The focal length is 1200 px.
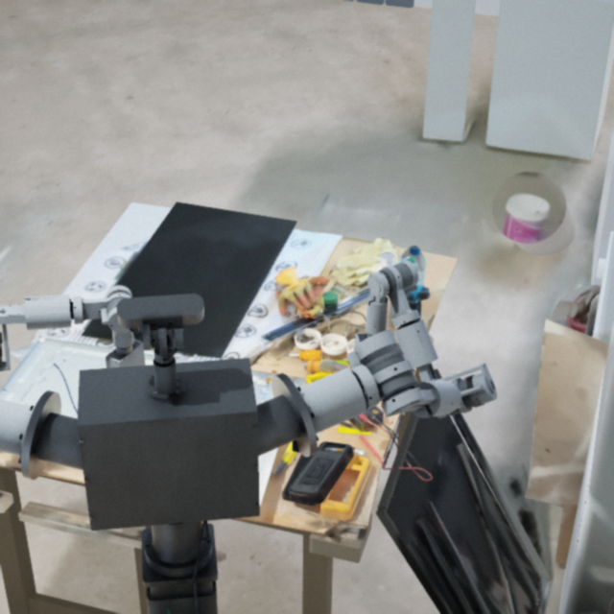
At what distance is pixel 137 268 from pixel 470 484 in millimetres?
1175

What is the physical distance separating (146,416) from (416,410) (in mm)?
597

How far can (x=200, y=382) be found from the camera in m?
2.212

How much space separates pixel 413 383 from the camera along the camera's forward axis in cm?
232.3

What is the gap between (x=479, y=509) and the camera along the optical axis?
11.426ft

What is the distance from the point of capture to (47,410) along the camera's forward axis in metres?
2.204

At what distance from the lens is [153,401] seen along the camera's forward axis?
2.165 m

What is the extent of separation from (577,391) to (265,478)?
1101 millimetres

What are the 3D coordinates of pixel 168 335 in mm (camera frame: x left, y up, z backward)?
(246, -50, -2122)

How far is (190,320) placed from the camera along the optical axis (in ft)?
7.064

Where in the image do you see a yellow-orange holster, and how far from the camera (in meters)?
[363, 464], 2.849 meters

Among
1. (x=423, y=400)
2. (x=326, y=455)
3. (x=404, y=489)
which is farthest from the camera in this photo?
(x=404, y=489)

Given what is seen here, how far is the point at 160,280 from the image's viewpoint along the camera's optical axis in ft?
11.598

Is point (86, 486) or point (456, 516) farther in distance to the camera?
point (456, 516)

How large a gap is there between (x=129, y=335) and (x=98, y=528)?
0.564 meters

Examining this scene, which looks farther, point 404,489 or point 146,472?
point 404,489

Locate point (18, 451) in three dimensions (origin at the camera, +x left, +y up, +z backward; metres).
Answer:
(0.531, -0.266, -2.203)

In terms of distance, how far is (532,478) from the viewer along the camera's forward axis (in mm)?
3687
